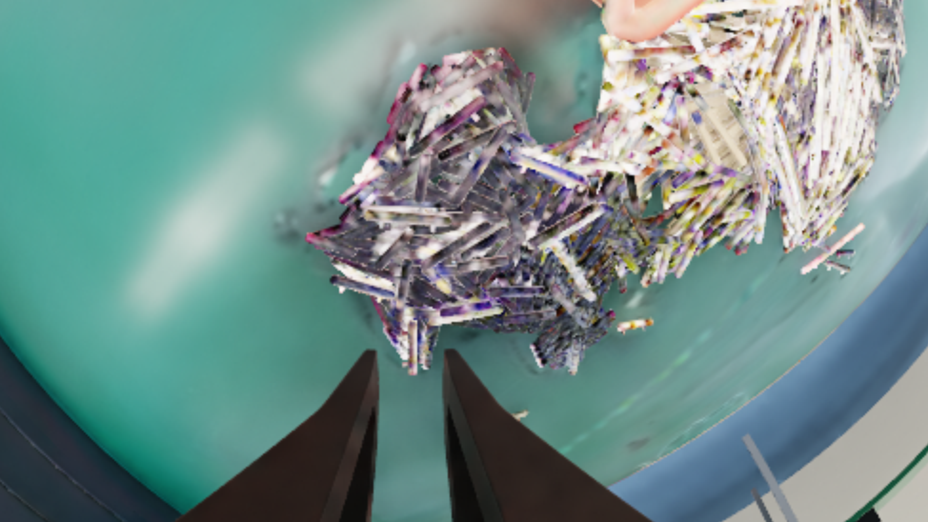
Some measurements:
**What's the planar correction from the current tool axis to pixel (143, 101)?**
Roughly 2.7 in left and 2.8 in up.

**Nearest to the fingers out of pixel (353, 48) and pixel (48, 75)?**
The nearer one: pixel (353, 48).

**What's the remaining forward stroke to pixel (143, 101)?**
0.5 in along the approach axis.

